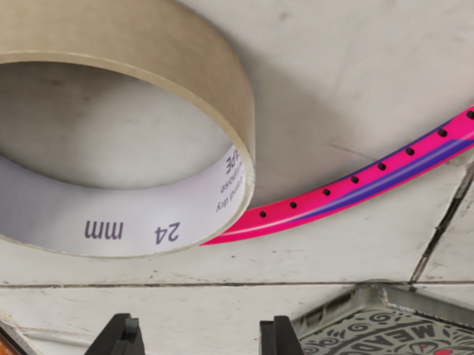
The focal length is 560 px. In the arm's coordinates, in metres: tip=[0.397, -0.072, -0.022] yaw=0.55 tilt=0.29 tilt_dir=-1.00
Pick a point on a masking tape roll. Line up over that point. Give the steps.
Masking tape roll: at (162, 215)
Spot straight below the gripper: (211, 92)
Error right in the picture: about -0.016 m
Error up in the picture: about -0.042 m
Picture right, in the arm's axes = (cos(yaw), sin(yaw)) = (cos(0.55), sin(0.55)) = (0.853, 0.523)
Picture up, in the arm's axes = (-sin(yaw), cos(yaw)) = (-0.523, 0.853)
Move = error right * picture right + error up * picture up = -0.016 * (0.853, 0.523) + (-0.042) * (-0.523, 0.853) = (0.008, -0.044) m
Target = tip + move = (0.397, -0.072) + (0.008, -0.044) = (0.405, -0.116) m
Distance to move = sqrt(0.008^2 + (-0.044)^2) = 0.045 m
Lined up to begin with (within 0.02 m)? 0.045 >= 0.02, so no
